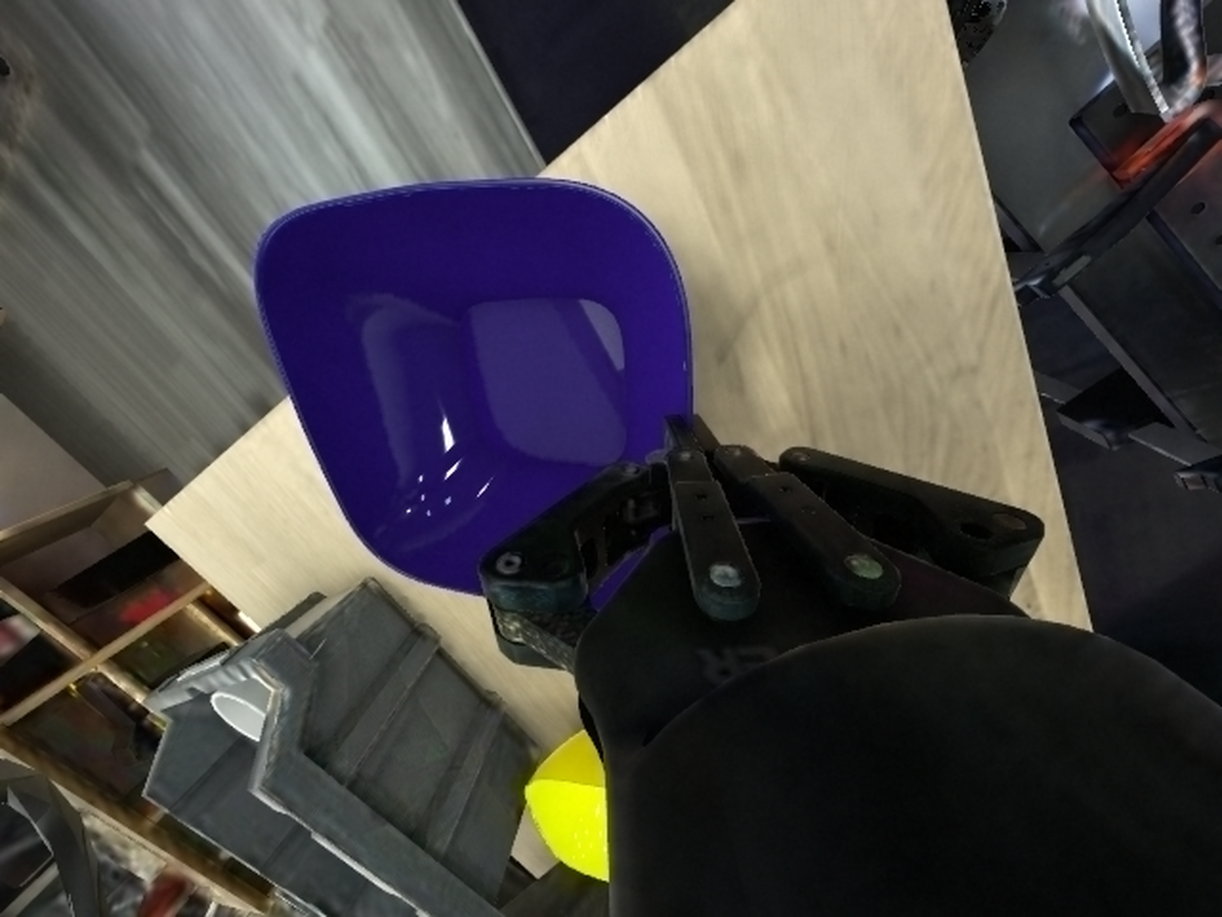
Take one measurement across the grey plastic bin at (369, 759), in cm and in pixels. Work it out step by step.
Real size ≈ 33.9 cm
Opposite edges: (213, 657), (509, 855)
Apparent size = √((509 − 213)² + (855 − 657)²) = 356 px
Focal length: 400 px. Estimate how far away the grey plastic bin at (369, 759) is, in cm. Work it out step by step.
Distance = focal length × real size / apparent size = 400 × 33.9 / 356 = 38.1 cm
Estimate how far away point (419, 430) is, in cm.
25.5
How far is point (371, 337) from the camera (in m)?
0.22
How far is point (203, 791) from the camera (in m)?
0.43
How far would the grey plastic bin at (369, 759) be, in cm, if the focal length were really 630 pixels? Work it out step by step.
Distance = focal length × real size / apparent size = 630 × 33.9 / 356 = 60.0 cm
